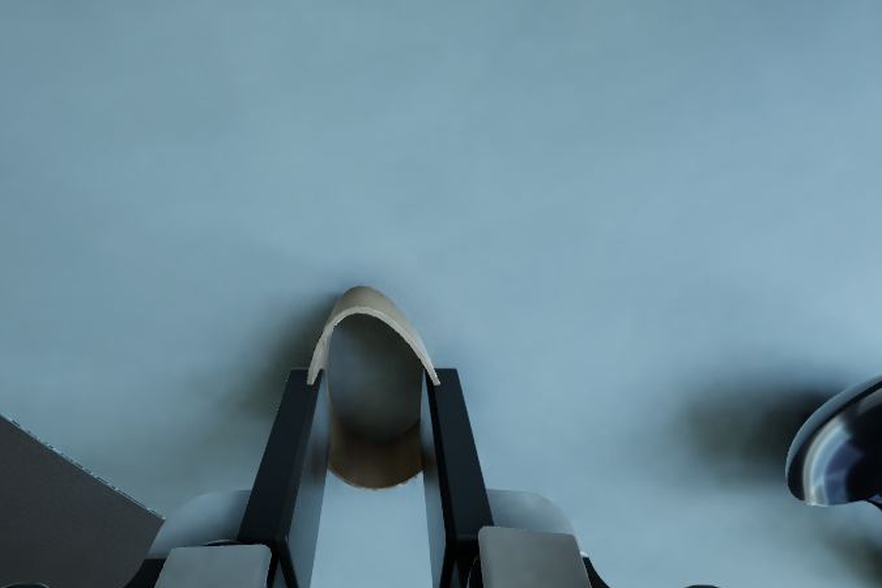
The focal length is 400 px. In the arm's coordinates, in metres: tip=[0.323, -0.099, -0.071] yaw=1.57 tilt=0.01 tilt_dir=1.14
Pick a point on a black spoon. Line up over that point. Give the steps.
Black spoon: pixel (864, 452)
Spot straight below the gripper: (375, 385)
Error right in the image ≈ 0.127 m
Error up in the image ≈ -0.022 m
Image right, in the arm's axes = (cos(yaw), sin(yaw)) = (cos(1.57), sin(1.57)) = (0.001, 1.000)
Image up, in the arm's axes = (-sin(yaw), cos(yaw)) = (-1.000, 0.001)
Move = error right * image right + error up * image up = 0.127 * (0.001, 1.000) + (-0.022) * (-1.000, 0.001) = (0.022, 0.127) m
New position = tip + move = (0.323, -0.099) + (0.022, 0.127) = (0.345, 0.028) m
Distance to move = sqrt(0.022^2 + 0.127^2) = 0.129 m
Lined up already (within 0.02 m)? 0.129 >= 0.02, so no
